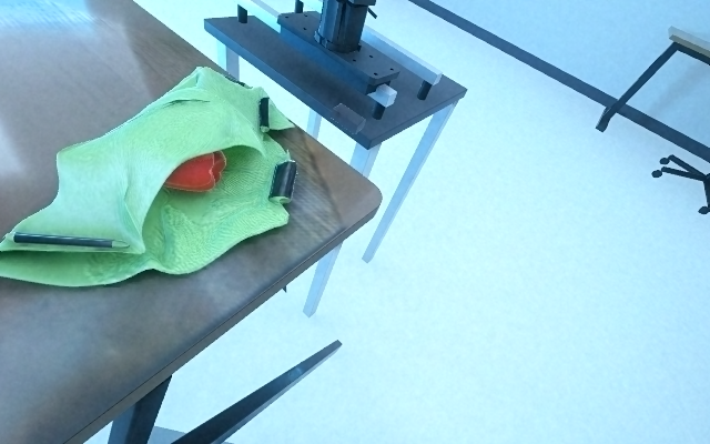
Prompt: For this image, determine the depth of the green cloth @ (119, 241). Use a full sentence.
Response: The range from the camera to the green cloth @ (119, 241) is 184 millimeters.

Prompt: In terms of distance from the camera, does the spot at (79, 266) exceed the spot at (99, 377)? Reply YES or NO.
Response: YES

Prompt: Tell me which of the spot at (42, 316) and the spot at (190, 57) sits nearer to the lens. Use a full sentence.
Response: Of the spot at (42, 316) and the spot at (190, 57), the lower depth value goes to the spot at (42, 316).

Prompt: Estimate depth: the spot at (162, 393). Use a full sentence.
Response: The spot at (162, 393) has a depth from the camera of 201 millimeters.

Prompt: depth of the spot at (303, 215)
Use a full sentence.
Response: From the lens, the spot at (303, 215) is about 268 millimeters away.

